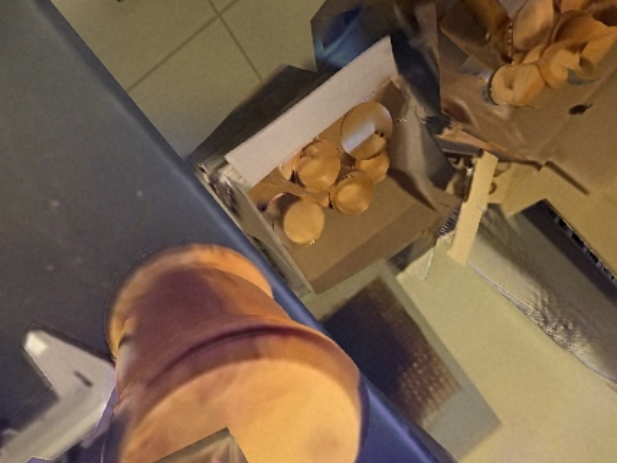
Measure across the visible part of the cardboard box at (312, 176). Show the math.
True size ≈ 38.9 cm
Endpoints: (242, 229), (409, 104)
Size in pixels = √((409 − 242)² + (229 − 104)²) = 209 px
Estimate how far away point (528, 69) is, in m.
0.85
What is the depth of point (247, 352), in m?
0.14
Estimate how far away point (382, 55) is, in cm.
67.6
